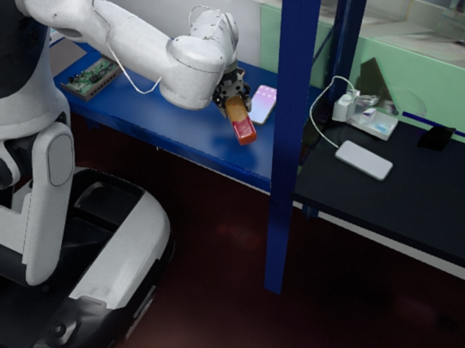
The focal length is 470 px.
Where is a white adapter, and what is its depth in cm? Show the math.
Pixel: (340, 108)
Opposite edges: (341, 121), (347, 94)
Apparent size = √((347 − 341)² + (121 − 94)²) = 28 px
True size ≈ 8.1 cm
Distance = focal length × true size ÷ apparent size = 470 × 8.1 ÷ 28 = 136.0 cm
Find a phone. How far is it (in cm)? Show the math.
Pixel: (343, 153)
Opposite edges: (339, 147), (388, 173)
Apparent size = √((388 − 339)² + (173 − 147)²) = 55 px
True size ≈ 16.0 cm
Distance = focal length × true size ÷ apparent size = 470 × 16.0 ÷ 55 = 136.7 cm
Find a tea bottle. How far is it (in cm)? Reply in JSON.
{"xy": [245, 134], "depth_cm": 128.5}
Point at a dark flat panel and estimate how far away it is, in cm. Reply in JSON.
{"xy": [376, 82], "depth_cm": 140.0}
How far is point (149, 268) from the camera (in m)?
1.630
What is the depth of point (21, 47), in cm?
100.4
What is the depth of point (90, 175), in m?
1.844
